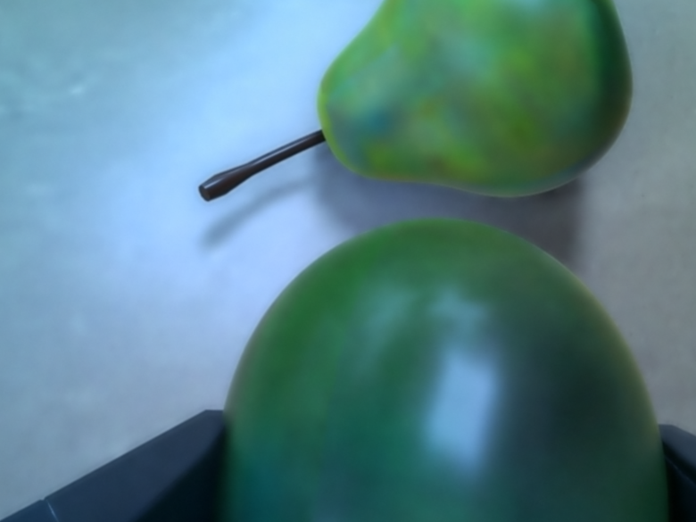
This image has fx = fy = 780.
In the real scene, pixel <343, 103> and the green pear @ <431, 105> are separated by 2.5 cm, point to point.
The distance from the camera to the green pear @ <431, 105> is 18.3 cm.
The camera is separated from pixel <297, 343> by 9.1 cm.
